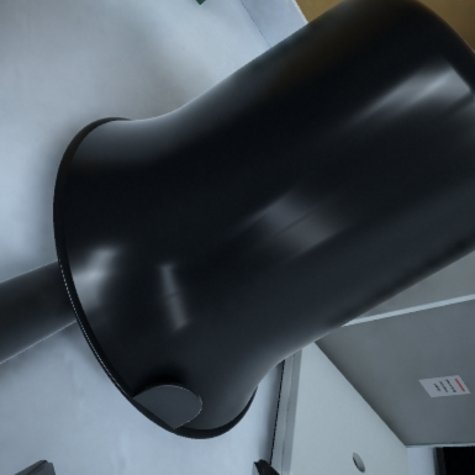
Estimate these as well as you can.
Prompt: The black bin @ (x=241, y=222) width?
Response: Looks like 117 mm.

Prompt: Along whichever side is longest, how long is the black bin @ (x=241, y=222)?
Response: 169 mm or so.

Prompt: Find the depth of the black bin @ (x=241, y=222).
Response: I'd say 160 mm.

